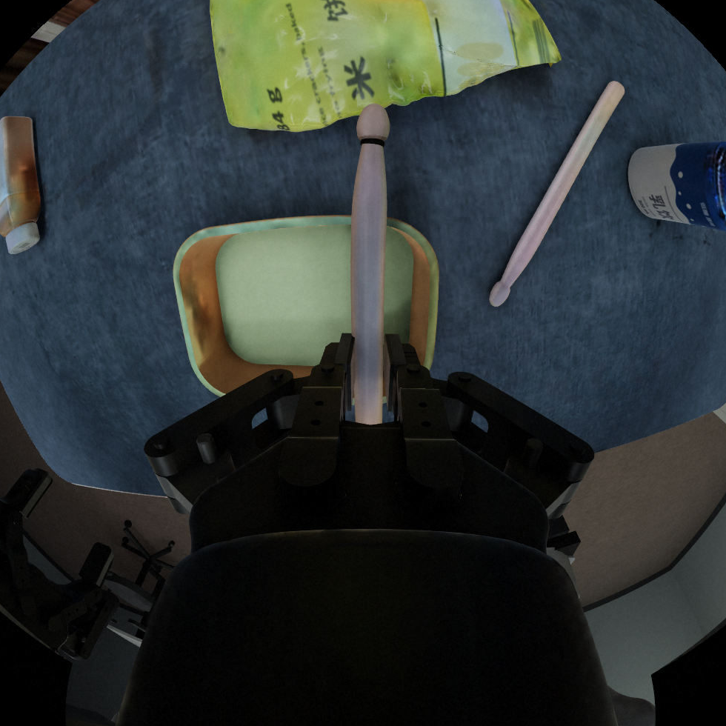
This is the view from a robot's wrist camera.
As for the bottle @ column 32, row 212 and the wooden stick @ column 364, row 313, the farther away is the bottle.
Depth comparison of the spot at pixel column 533, row 243 and the spot at pixel column 242, row 435: the farther is the spot at pixel column 533, row 243.
The z-distance from the camera to the spot at pixel column 321, row 523 is 5.9 centimeters.
The range from the camera to the spot at pixel column 395, row 601 is 2.3 centimeters.
The depth of the spot at pixel column 101, row 607 is 14.2 centimeters.
Seen from the camera, the spot at pixel column 39, row 401 lies further off than the spot at pixel column 212, row 172 by about 10.8 centimeters.
